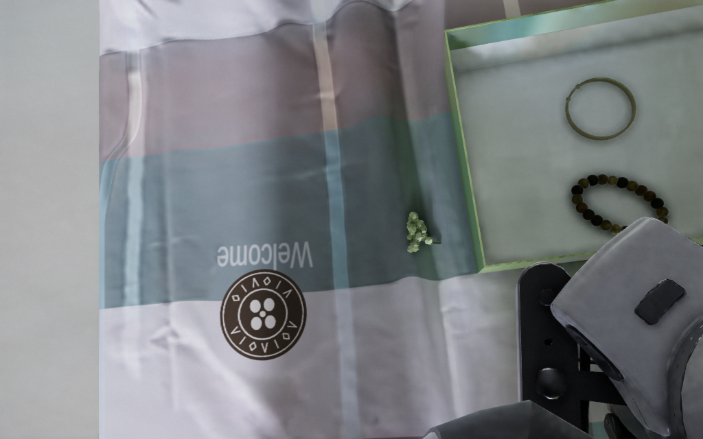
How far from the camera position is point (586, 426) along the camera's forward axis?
254mm

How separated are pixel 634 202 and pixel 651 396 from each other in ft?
0.958

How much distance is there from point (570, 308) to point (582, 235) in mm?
250

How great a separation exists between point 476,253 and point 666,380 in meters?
0.241

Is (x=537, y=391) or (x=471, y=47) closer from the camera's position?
(x=537, y=391)

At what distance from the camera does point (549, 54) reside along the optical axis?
49.2 cm

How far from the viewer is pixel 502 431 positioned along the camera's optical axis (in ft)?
0.453

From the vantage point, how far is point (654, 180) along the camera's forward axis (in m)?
0.458

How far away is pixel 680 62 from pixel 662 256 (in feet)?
1.108

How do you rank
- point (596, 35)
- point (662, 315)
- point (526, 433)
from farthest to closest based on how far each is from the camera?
1. point (596, 35)
2. point (662, 315)
3. point (526, 433)

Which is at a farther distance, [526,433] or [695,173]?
[695,173]

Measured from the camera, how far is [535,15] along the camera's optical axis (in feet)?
1.408

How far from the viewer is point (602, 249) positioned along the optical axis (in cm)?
24.2

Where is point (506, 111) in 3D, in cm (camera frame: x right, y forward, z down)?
(14.8, 49.0, -10.3)

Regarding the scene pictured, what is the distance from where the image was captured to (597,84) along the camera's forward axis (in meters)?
0.482

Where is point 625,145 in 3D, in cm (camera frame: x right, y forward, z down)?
(24.8, 46.7, -6.7)

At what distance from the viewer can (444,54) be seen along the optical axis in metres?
0.471
